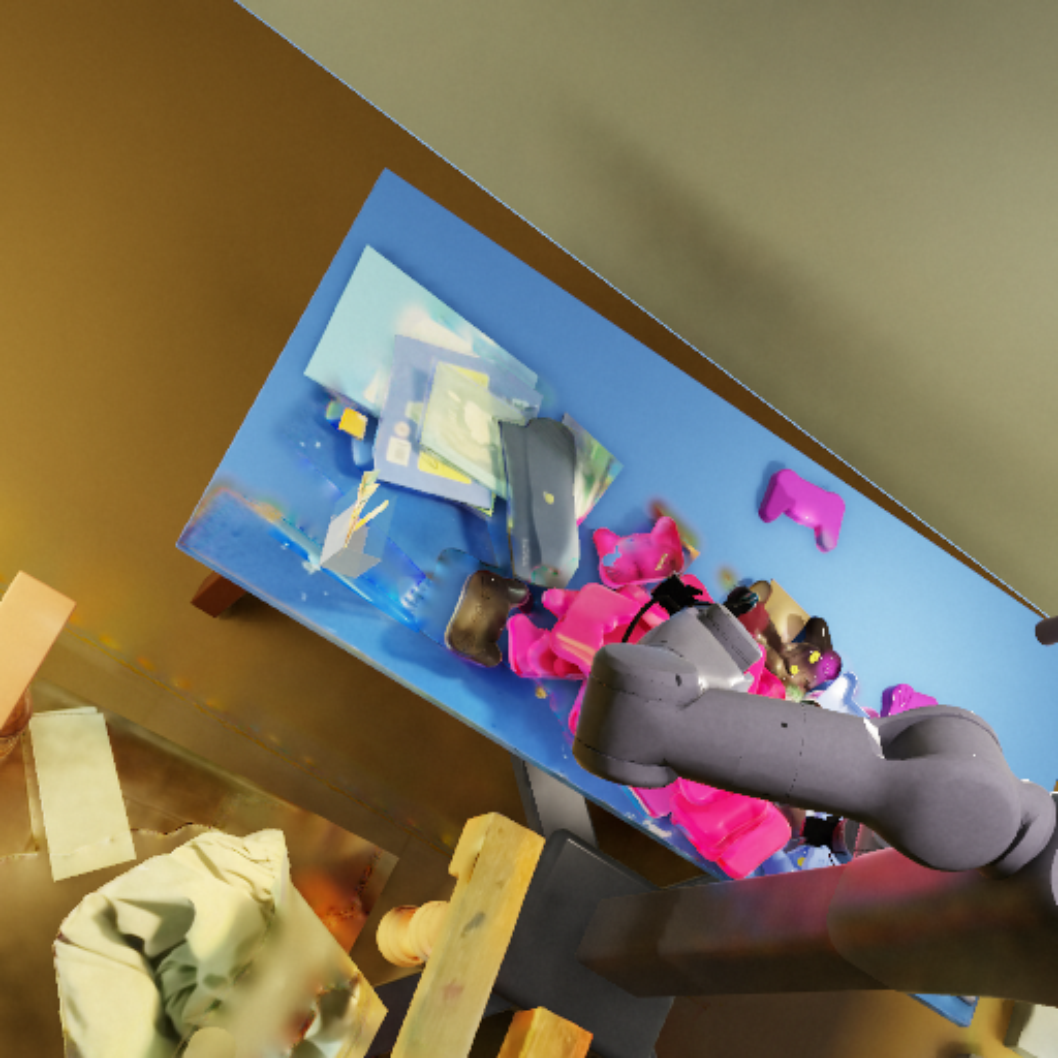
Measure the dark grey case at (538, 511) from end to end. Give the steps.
Physical size ≈ 22.7 cm
Opposite edges: (538, 417), (538, 586)
Size in the image = 586 - 417 = 169 px
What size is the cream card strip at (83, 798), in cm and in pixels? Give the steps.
Physical size ≈ 19.4 cm
Opposite edges: (71, 715), (94, 869)
Size in the image = √((94 - 71)² + (869 - 715)²) = 156 px
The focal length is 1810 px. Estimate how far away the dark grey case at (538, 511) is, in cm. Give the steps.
Depth = focal length × physical size / size in the image = 1810 × 22.7 / 169 = 243.1 cm
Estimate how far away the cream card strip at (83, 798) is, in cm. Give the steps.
Depth = focal length × physical size / size in the image = 1810 × 19.4 / 156 = 225.1 cm
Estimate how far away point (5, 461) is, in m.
2.599
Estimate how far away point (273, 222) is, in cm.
286.1
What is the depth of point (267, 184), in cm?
287.3
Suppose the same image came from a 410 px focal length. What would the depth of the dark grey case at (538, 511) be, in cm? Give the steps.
Depth = focal length × physical size / size in the image = 410 × 22.7 / 169 = 55.1 cm
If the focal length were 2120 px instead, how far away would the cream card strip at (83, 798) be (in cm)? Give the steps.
Depth = focal length × physical size / size in the image = 2120 × 19.4 / 156 = 263.6 cm
